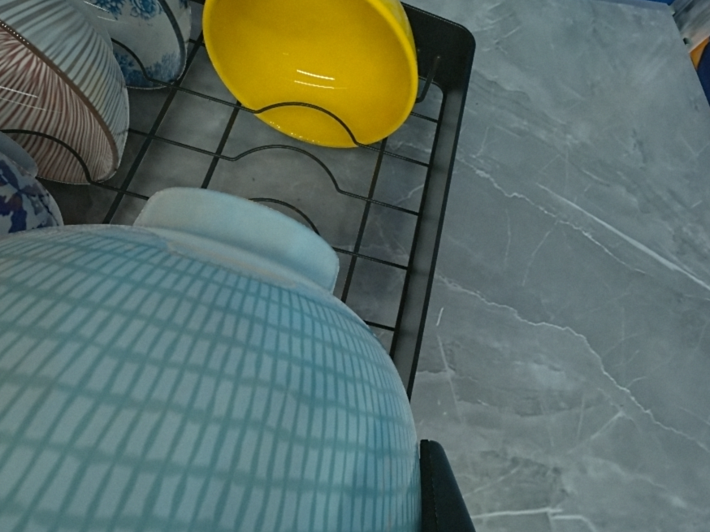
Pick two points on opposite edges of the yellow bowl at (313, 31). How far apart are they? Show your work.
Real size ≈ 10.2 cm
Edges: (205, 0), (417, 66)
Apparent size = √((417 − 205)² + (66 − 0)²) = 222 px
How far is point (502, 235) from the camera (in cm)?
28.3
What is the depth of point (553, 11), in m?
0.375
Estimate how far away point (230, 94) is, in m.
0.273
